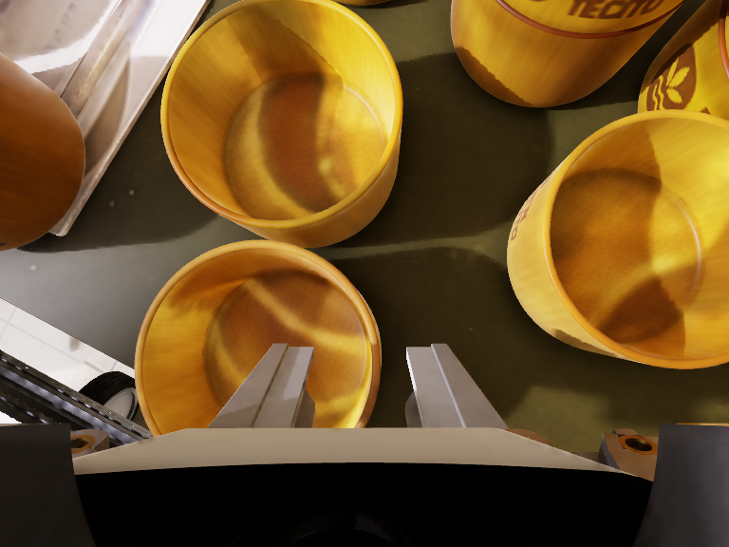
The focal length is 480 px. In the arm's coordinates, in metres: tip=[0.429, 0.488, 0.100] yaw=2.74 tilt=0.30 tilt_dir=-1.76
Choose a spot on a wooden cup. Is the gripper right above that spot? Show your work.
Wooden cup: at (328, 88)
Where the gripper would land: (369, 364)
Offset right in the picture ≈ -0.019 m
Offset up in the picture ≈ 0.121 m
Picture right, in the arm's axes = (cos(yaw), sin(yaw)) = (cos(2.74), sin(2.74)) = (-0.920, 0.391)
Picture up, in the arm's axes = (-sin(yaw), cos(yaw)) = (-0.391, -0.920)
Move = offset right × picture right + offset up × picture up = -0.019 × (-0.920, 0.391) + 0.121 × (-0.391, -0.920) = (-0.030, -0.119) m
Target = tip + move = (0.429, 0.488) + (-0.030, -0.119) = (0.399, 0.369) m
Length of the move = √((-0.030)² + (-0.119)²) = 0.123 m
Lined up (within 0.02 m)? 0.123 ≥ 0.02, so no
